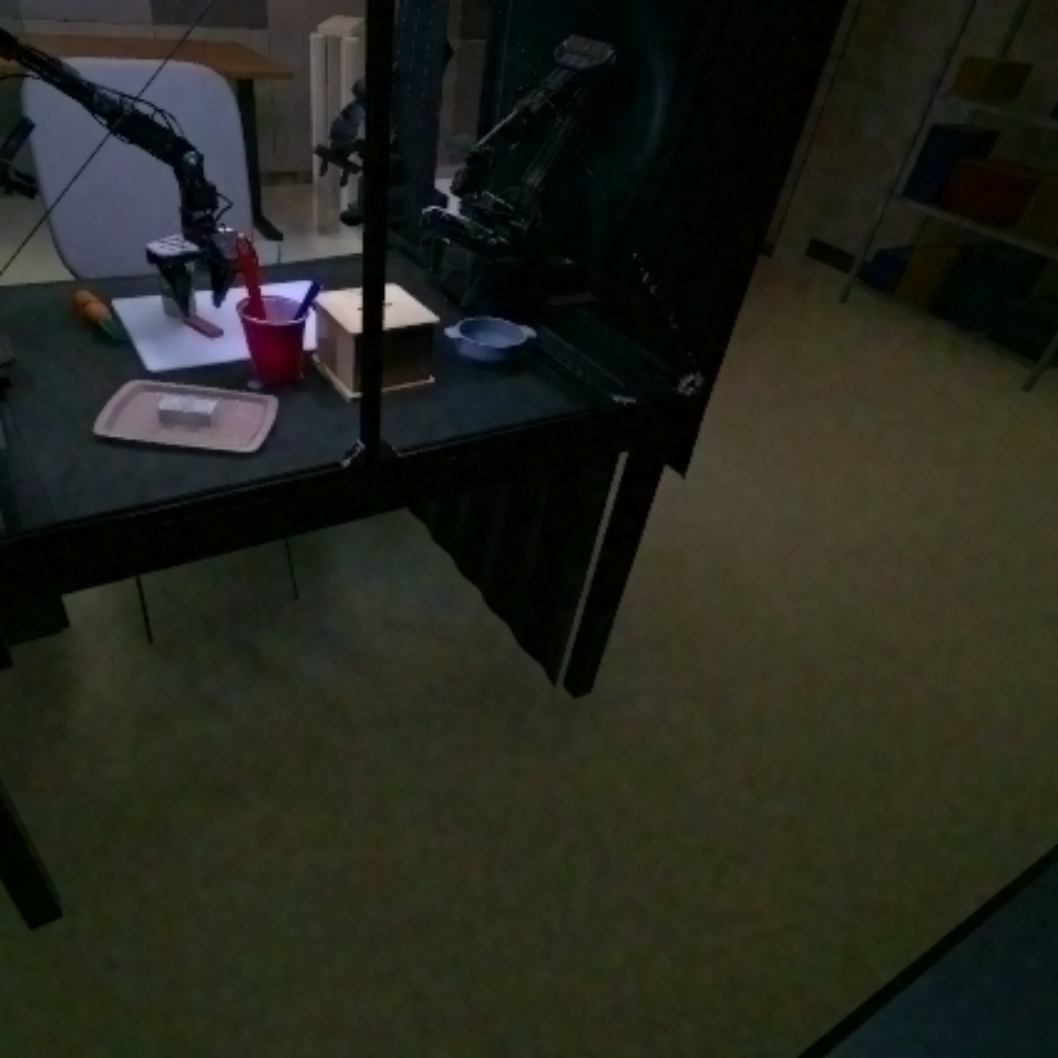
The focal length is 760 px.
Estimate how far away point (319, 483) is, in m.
0.977
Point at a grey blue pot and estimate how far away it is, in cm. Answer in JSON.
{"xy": [490, 334], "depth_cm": 133.3}
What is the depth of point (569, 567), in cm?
157.5
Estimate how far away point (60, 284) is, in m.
1.361
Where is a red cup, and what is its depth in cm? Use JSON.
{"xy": [271, 353], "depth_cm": 111.0}
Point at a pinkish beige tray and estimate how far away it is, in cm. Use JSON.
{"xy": [247, 408], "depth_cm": 109.9}
